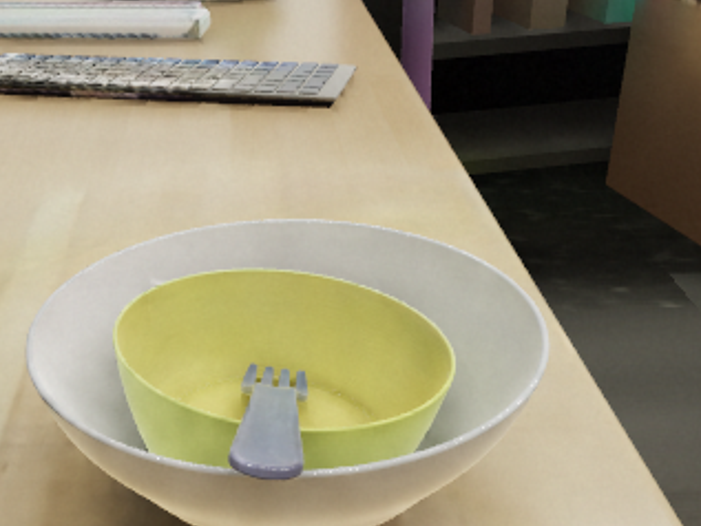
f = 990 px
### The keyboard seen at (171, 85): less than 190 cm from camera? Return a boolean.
true

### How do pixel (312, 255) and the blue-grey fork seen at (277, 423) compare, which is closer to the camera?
Closer: the blue-grey fork seen at (277, 423)

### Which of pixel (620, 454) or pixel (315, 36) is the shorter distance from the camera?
That's pixel (620, 454).

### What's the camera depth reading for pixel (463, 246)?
Pixel (463, 246) sits about 58.0 cm away.

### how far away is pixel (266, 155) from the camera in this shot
Roughly 72.0 cm.

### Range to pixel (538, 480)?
Roughly 38.3 cm from the viewpoint.

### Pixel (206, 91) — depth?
Maybe 83.0 cm.

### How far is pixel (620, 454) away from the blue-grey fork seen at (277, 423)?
Around 18.7 cm.

